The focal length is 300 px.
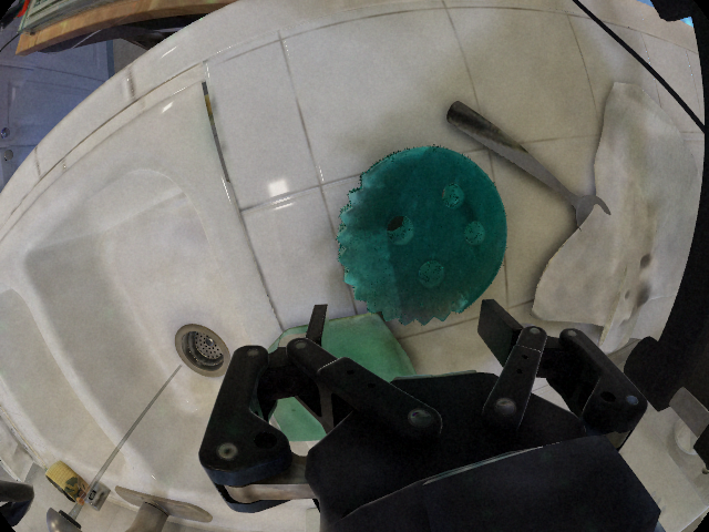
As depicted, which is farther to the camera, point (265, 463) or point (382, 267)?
point (382, 267)

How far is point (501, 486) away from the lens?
1.18 inches

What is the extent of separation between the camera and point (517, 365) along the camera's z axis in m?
0.09

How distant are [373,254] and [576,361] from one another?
116 mm

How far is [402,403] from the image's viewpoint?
74mm

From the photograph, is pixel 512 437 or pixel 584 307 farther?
pixel 584 307

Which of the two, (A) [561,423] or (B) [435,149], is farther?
(B) [435,149]

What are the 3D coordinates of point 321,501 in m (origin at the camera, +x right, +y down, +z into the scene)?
(-0.008, 0.055, 0.054)

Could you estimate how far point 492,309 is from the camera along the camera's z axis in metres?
0.14

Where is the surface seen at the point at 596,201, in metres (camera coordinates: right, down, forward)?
(0.188, -0.050, 0.173)

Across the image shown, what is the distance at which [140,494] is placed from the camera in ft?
1.09

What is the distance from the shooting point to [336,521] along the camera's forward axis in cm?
4.3

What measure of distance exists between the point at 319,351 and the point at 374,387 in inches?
1.26

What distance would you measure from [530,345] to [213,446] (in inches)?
4.58

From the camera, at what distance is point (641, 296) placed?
19.1 cm

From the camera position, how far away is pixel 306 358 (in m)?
0.10

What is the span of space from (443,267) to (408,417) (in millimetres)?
97
